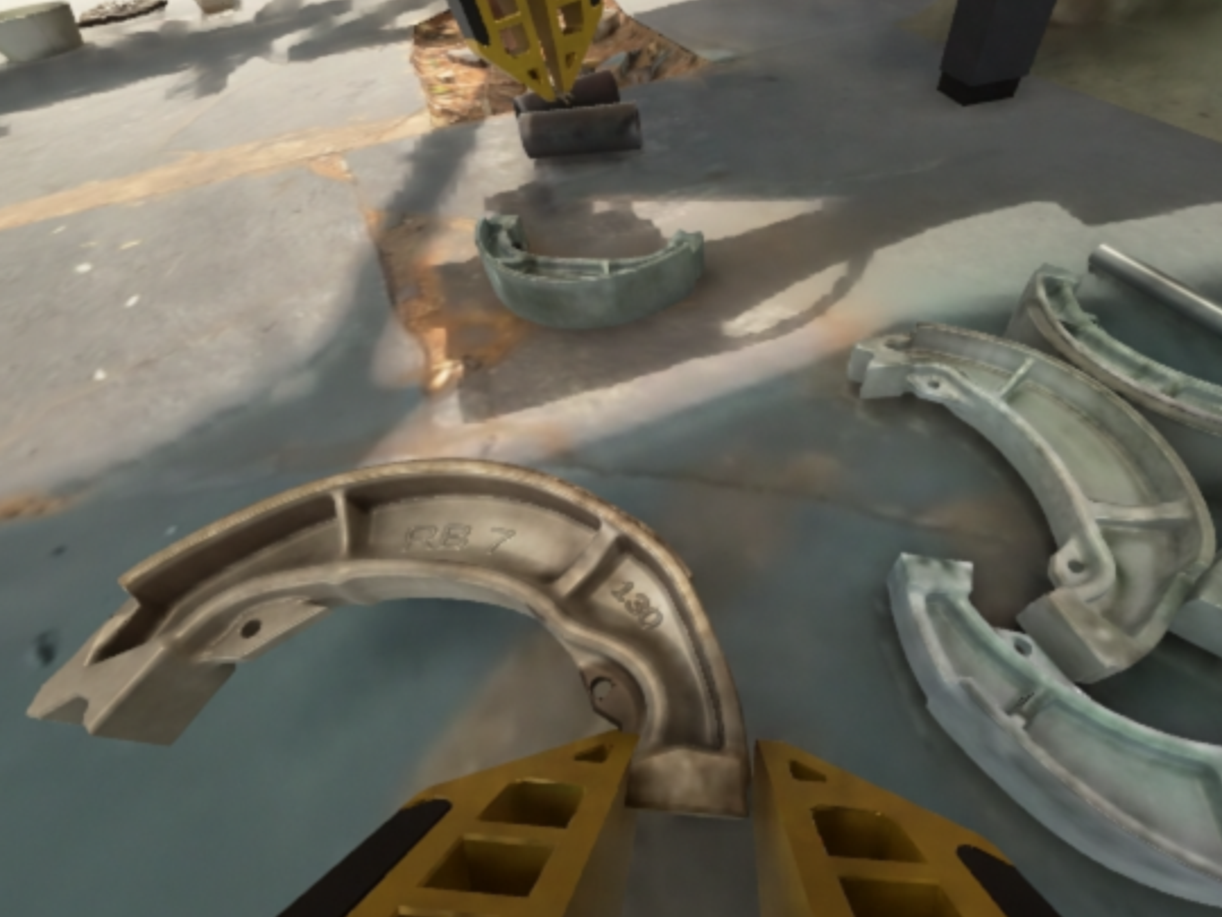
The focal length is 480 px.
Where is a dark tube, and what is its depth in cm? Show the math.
Position in the image: (616, 125)
Edge pixels: (520, 137), (640, 125)
Size in pixels = sqrt((640 - 520)**2 + (137 - 125)**2) = 121 px
Actual size ~ 8.4 cm
Depth = focal length * actual size / size in pixels = 480 * 8.4 / 121 = 33.3 cm
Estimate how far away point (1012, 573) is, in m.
0.145
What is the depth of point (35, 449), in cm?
21.7
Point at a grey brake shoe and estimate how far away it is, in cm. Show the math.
Position in the image: (1114, 508)
Edge pixels: (949, 326), (1164, 633)
Size in pixels = sqrt((1164 - 949)**2 + (633 - 326)**2) = 375 px
Actual size ~ 11.1 cm
Depth = focal length * actual size / size in pixels = 480 * 11.1 / 375 = 14.2 cm
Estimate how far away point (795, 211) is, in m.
0.279
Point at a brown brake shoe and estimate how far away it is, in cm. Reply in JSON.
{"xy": [591, 580], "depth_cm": 10.0}
